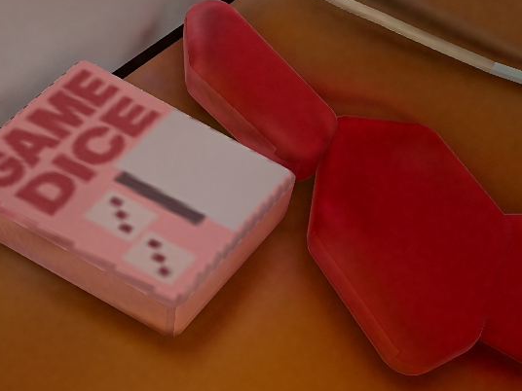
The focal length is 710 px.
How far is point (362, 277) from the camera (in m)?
0.161
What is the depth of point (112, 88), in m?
0.187
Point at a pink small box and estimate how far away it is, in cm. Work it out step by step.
Location: (197, 208)
Edges: (2, 125), (244, 262)
Size in the image = sqrt((244 - 2)^2 + (262 - 125)^2) = 278 px
Real size: about 6.9 cm
Depth = focal length * real size / size in the image = 710 * 6.9 / 278 = 17.6 cm
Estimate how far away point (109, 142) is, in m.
0.176
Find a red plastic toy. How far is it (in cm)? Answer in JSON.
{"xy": [418, 231], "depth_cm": 16.9}
